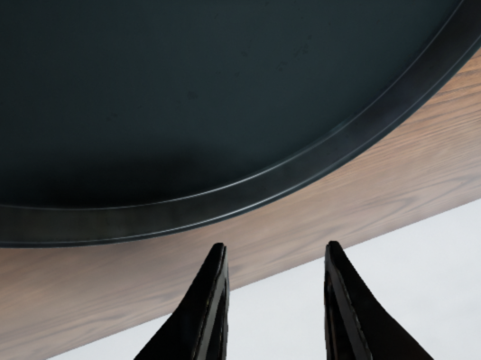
Query: How far forward until the jaws are level with the surface at (24,139)?
Result: 6.9 cm.
Query: Euclidean distance, fingertips → the surface at (361,191)?
Result: 27.8 cm.
Query: How far are you from the surface at (400,171)? Measure from the fingertips.
Result: 28.7 cm.
Query: Looking at the gripper, is the surface at (24,139) off to its left or its right?
Result: Left.
